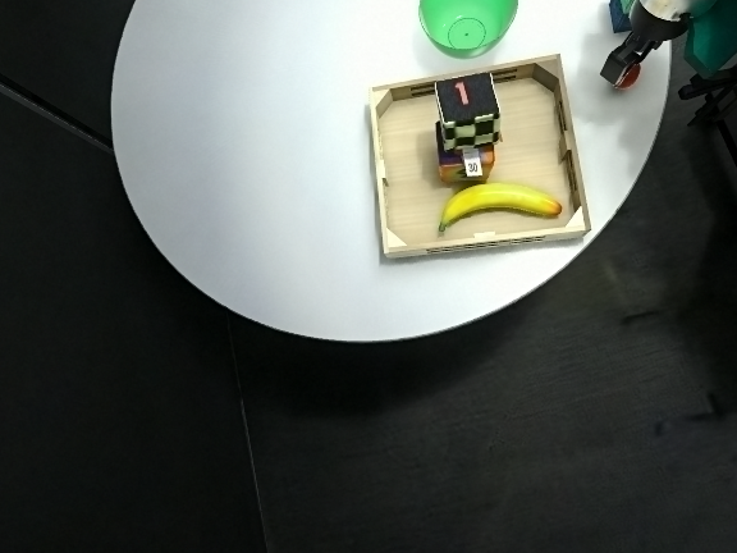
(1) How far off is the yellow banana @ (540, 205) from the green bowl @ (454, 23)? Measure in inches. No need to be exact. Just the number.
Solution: 14
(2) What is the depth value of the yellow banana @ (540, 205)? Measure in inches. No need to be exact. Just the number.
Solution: 33
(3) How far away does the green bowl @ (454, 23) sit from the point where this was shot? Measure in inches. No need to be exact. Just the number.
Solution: 36
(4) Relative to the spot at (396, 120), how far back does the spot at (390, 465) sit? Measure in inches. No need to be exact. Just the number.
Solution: 26
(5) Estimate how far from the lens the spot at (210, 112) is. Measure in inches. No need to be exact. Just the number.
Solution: 39
